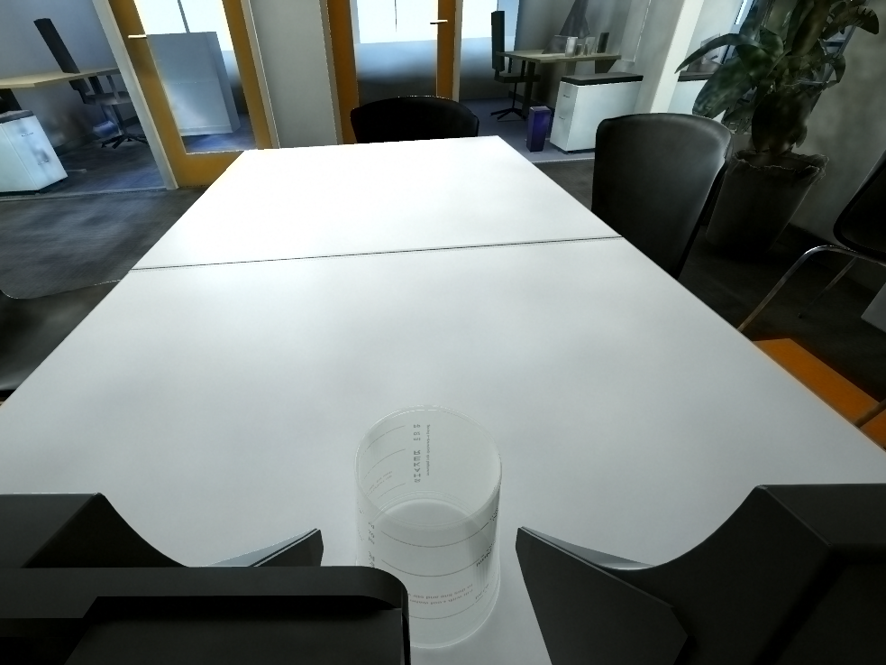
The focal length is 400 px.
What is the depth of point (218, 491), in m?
0.31
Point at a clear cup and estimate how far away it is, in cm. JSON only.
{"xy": [409, 498], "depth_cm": 17.2}
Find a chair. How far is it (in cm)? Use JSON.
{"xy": [871, 236], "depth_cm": 123.3}
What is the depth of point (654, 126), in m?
0.99
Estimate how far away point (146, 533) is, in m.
0.28
